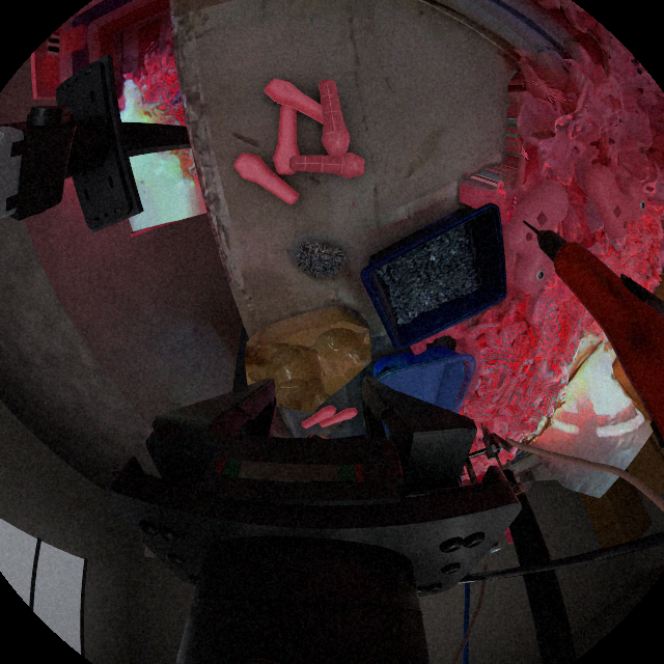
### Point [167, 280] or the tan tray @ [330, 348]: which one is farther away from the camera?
point [167, 280]

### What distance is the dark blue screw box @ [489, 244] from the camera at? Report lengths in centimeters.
31.4 cm

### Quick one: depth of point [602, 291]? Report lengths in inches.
4.0 in

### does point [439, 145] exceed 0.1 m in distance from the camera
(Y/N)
Y

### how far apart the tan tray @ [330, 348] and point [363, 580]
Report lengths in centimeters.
37.2 cm

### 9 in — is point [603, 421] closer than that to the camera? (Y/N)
N

